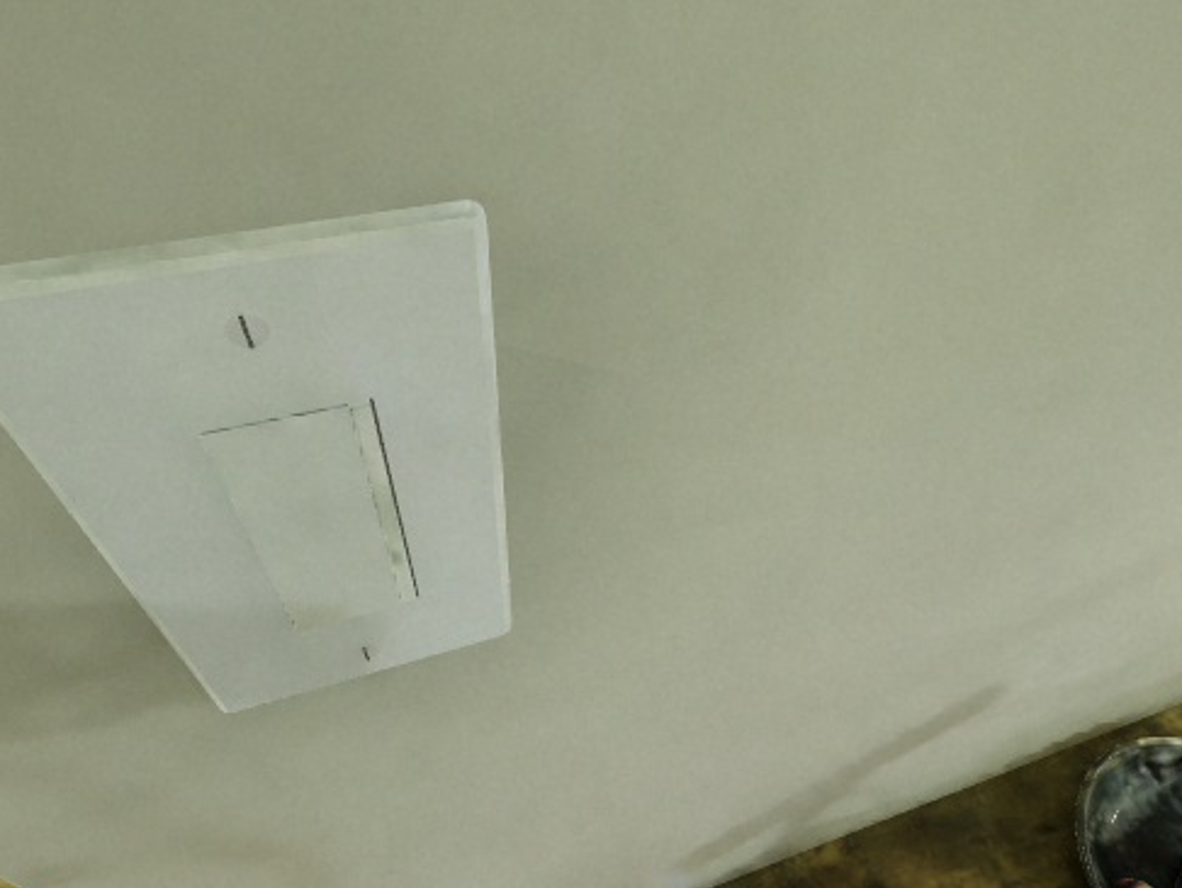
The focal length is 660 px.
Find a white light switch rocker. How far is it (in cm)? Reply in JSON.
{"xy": [288, 490], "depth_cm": 12.6}
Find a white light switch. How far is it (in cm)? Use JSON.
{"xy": [395, 293], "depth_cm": 10.6}
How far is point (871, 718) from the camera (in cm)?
38.1
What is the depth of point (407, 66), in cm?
8.9
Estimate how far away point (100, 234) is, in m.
0.091
